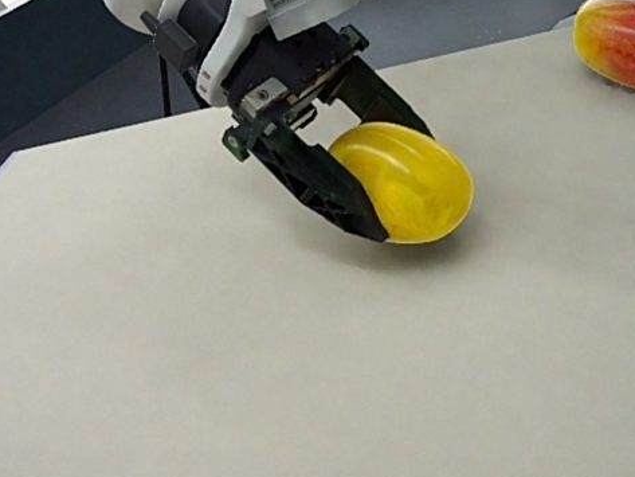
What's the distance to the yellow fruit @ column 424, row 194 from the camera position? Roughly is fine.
Somewhere near 30 cm.
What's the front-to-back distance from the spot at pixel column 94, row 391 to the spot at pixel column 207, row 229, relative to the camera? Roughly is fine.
I'd say 9 cm.
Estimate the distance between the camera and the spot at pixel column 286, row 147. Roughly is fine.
About 30 cm.
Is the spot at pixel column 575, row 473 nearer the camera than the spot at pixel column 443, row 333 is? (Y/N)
Y
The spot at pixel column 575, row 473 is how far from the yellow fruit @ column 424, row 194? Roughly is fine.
I get 12 cm.
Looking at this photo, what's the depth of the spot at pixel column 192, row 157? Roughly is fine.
The spot at pixel column 192, row 157 sits about 48 cm away.
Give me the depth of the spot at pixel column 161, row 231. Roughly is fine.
The camera is 41 cm from the spot at pixel column 161, row 231.
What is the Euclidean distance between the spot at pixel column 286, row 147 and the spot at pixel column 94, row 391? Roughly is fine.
Somewhere around 14 cm.
